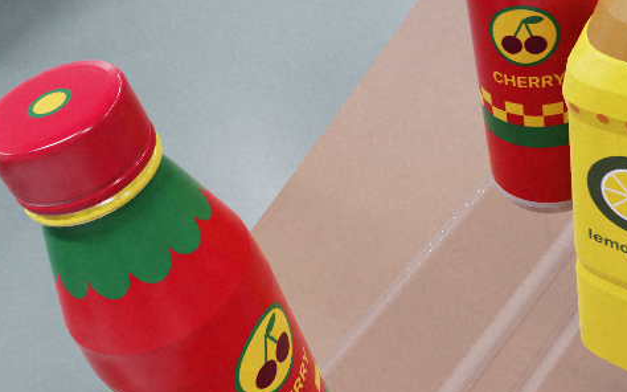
Which is at less depth: point [531, 24] or the red bottle at [127, 286]? red bottle at [127, 286]
Let me check the distance from the red bottle at [127, 286] to point [531, 24]. Use cm. Just the number. 18.6
Checking: how far is point [392, 192] from my camera right now in cm? Just the number. 58.8
Point [372, 150] — depth in cm? Just the number. 63.3
From this vantage point, how far off is point [605, 201] in cm? Just the number. 27.1
Which sits in front relative to the camera, point [171, 288] or point [598, 334]? point [171, 288]
Point [176, 341] — depth in cm? Just the number. 18.2
